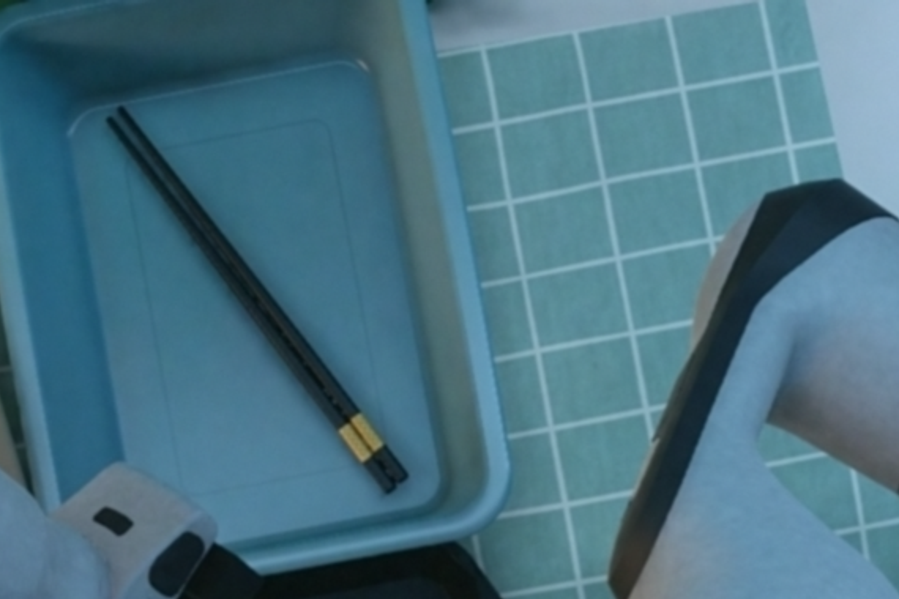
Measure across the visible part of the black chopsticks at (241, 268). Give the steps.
Physical size ~ 24.2 cm
Edge pixels: (118, 107), (404, 480)
Size in the image = sqrt((404 - 118)**2 + (480 - 107)**2) = 470 px
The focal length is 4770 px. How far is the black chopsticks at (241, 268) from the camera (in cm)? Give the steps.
Depth = focal length * physical size / size in the image = 4770 * 24.2 / 470 = 245.6 cm
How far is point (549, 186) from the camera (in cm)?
240.9
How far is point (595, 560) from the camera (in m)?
2.38
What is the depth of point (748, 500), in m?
1.76
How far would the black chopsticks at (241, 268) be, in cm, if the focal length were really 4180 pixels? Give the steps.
Depth = focal length * physical size / size in the image = 4180 * 24.2 / 470 = 215.2 cm
